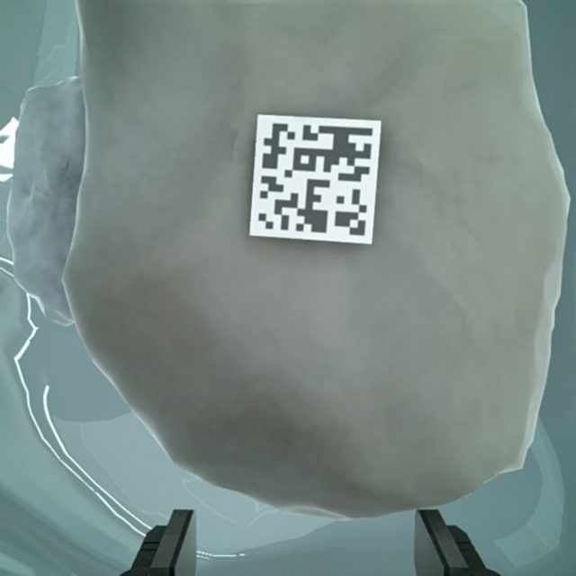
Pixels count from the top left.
The side of the gripper that the surface at column 67, row 105 is on is the left.
To bring the fingertips to the surface at column 87, row 35, the gripper must move 0.07 m to the left, 0.16 m up and 0.01 m forward.
The photo places the surface at column 45, row 151 at a depth of 0.23 m.
